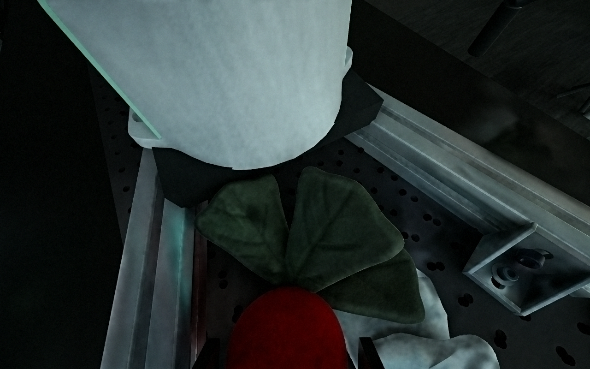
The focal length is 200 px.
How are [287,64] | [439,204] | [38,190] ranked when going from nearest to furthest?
1. [287,64]
2. [439,204]
3. [38,190]

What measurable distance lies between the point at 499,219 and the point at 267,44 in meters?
0.191

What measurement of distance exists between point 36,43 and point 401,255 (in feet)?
2.057

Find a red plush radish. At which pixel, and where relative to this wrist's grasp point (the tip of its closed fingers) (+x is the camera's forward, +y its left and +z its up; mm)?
[338,262], offset (-18, -26, 54)

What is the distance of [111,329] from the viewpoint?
0.358ft

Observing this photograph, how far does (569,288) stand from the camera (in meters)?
0.120

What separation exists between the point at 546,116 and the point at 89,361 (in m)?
0.505

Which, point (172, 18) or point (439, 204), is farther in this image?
point (439, 204)

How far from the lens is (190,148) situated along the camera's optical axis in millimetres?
128

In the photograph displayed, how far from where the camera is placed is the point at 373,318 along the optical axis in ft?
0.435

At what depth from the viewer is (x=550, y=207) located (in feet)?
0.461

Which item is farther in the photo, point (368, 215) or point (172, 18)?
point (368, 215)

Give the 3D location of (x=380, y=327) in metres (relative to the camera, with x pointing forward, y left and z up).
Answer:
(0.132, -0.057, -0.095)

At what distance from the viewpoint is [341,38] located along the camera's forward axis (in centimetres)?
11.8

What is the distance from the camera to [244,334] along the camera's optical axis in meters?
0.104

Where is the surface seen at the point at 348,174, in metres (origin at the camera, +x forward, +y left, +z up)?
(0.193, -0.052, 0.010)

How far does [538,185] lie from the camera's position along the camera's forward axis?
0.459 ft

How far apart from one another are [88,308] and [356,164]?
0.261 metres
